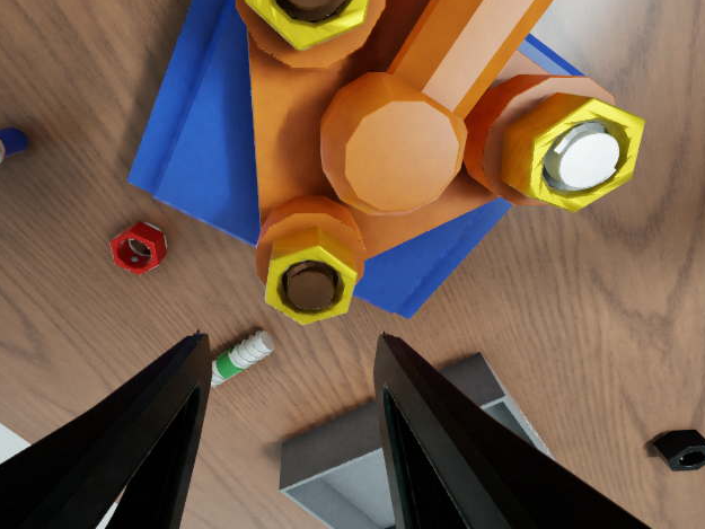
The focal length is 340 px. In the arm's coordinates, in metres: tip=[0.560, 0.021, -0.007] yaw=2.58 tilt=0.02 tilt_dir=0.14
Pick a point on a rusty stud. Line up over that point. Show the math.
Rusty stud: at (298, 282)
Spot straight below the gripper: (296, 292)
Error right in the picture ≈ 0.001 m
Error up in the picture ≈ 0.004 m
Picture right, in the arm's axes = (cos(yaw), sin(yaw)) = (cos(2.58), sin(2.58)) = (-0.846, 0.533)
Picture up, in the arm's axes = (-sin(yaw), cos(yaw)) = (-0.533, -0.846)
Move = error right × picture right + error up × picture up = 0.001 × (-0.846, 0.533) + 0.004 × (-0.533, -0.846) = (-0.003, -0.003) m
New position = tip + move = (0.560, 0.021) + (-0.003, -0.003) = (0.557, 0.018) m
Distance to move = √((-0.003)² + (-0.003)²) = 0.004 m
Lined up already (within 0.02 m)? 0.004 < 0.02, so yes
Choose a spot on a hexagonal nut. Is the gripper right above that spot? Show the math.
Hexagonal nut: at (336, 254)
Spot straight below the gripper: (296, 292)
Error right in the picture ≈ 0.014 m
Error up in the picture ≈ 0.012 m
Picture right, in the arm's axes = (cos(yaw), sin(yaw)) = (cos(2.58), sin(2.58)) = (-0.846, 0.533)
Picture up, in the arm's axes = (-sin(yaw), cos(yaw)) = (-0.533, -0.846)
Move = error right × picture right + error up × picture up = 0.014 × (-0.846, 0.533) + 0.012 × (-0.533, -0.846) = (-0.018, -0.003) m
New position = tip + move = (0.560, 0.021) + (-0.018, -0.003) = (0.542, 0.018) m
Distance to move = √((-0.018)² + (-0.003)²) = 0.018 m
Lined up (within 0.02 m)? 0.018 < 0.02, so yes
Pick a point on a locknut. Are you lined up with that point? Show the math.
Locknut: at (158, 247)
Spot straight below the gripper: (296, 292)
Error right in the picture ≈ -0.096 m
Error up in the picture ≈ -0.045 m (measured parallel to the ground, though from here the point appears above the landing spot)
Picture right, in the arm's axes = (cos(yaw), sin(yaw)) = (cos(2.58), sin(2.58)) = (-0.846, 0.533)
Picture up, in the arm's axes = (-sin(yaw), cos(yaw)) = (-0.533, -0.846)
Move = error right × picture right + error up × picture up = -0.096 × (-0.846, 0.533) + (-0.045) × (-0.533, -0.846) = (0.105, -0.013) m
New position = tip + move = (0.560, 0.021) + (0.105, -0.013) = (0.665, 0.008) m
Distance to move = √(0.105² + (-0.013)²) = 0.106 m
Lined up (within 0.02 m)? 0.106 ≥ 0.02, so no
